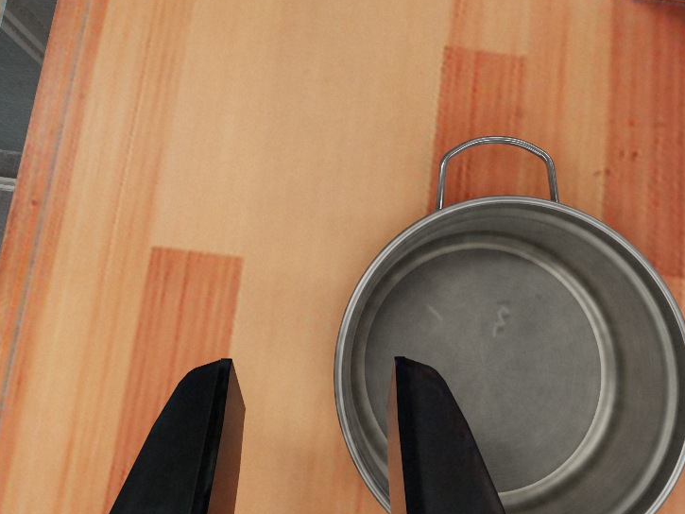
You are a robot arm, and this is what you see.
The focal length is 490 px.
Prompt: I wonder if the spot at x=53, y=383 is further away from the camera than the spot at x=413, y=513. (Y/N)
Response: Y.

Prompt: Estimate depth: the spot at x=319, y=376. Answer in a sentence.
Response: Seen from the camera, the spot at x=319, y=376 lies at a depth of 160 mm.

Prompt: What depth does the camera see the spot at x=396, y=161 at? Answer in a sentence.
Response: The camera is separated from the spot at x=396, y=161 by 172 mm.

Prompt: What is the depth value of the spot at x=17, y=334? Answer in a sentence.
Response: The camera sees the spot at x=17, y=334 at a depth of 159 mm.

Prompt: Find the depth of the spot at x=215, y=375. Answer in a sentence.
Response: The depth at the spot at x=215, y=375 is 102 mm.

